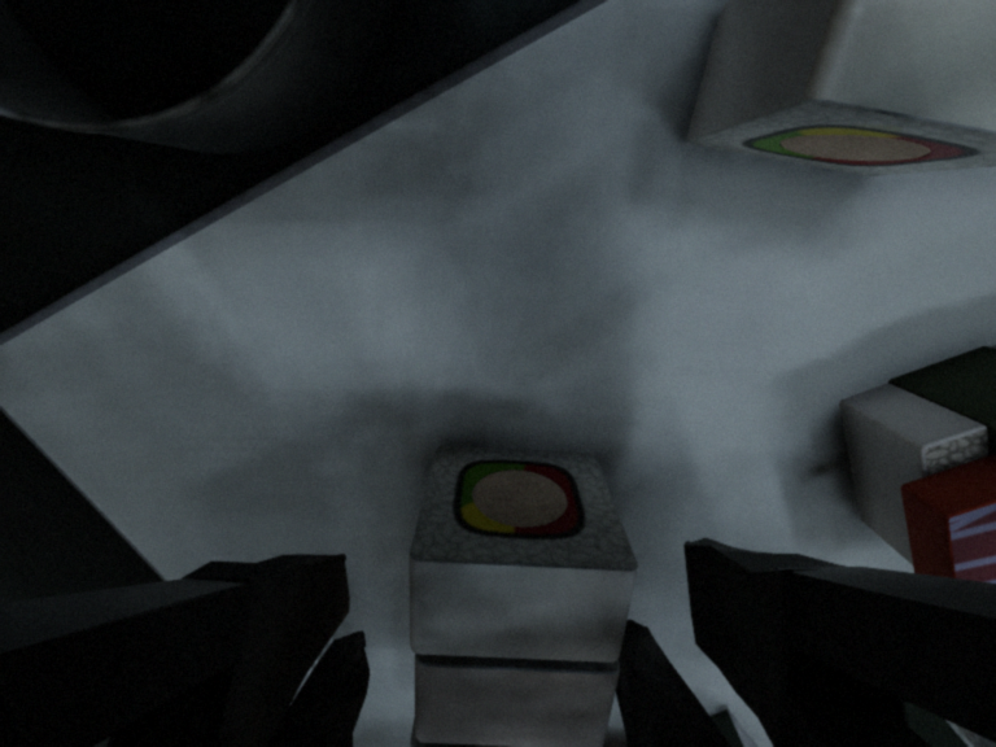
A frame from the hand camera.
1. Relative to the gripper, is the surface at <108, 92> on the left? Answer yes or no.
Yes
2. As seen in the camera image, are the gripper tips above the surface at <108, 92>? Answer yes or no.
No.
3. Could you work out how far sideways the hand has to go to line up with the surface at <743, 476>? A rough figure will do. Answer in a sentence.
That's 2 inches to the right.
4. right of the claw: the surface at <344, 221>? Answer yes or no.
No
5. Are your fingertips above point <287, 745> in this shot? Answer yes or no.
Yes.
